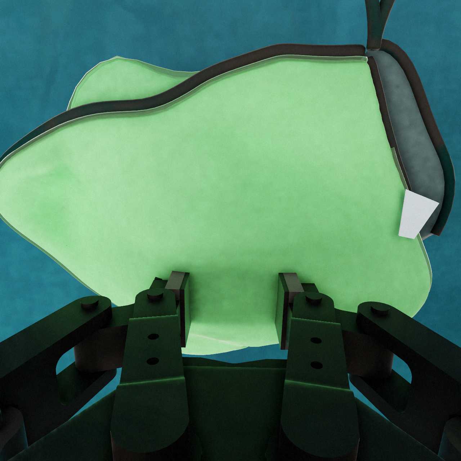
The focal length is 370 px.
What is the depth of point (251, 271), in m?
0.14
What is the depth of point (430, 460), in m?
0.06
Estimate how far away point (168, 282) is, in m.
0.12
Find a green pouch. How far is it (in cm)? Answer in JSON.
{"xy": [111, 200], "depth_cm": 15.1}
